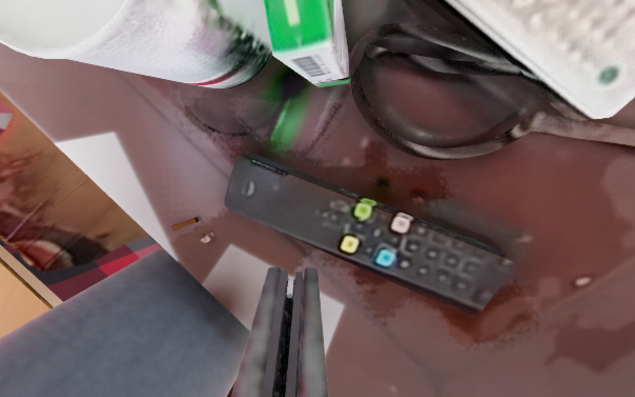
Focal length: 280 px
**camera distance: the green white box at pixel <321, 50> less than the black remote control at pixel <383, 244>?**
yes

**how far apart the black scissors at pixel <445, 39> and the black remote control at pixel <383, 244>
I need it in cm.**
11.4 cm

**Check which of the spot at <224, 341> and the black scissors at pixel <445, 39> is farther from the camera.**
the spot at <224, 341>

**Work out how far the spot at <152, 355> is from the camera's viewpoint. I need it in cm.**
20.1 cm

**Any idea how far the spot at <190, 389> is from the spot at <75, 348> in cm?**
8.5 cm

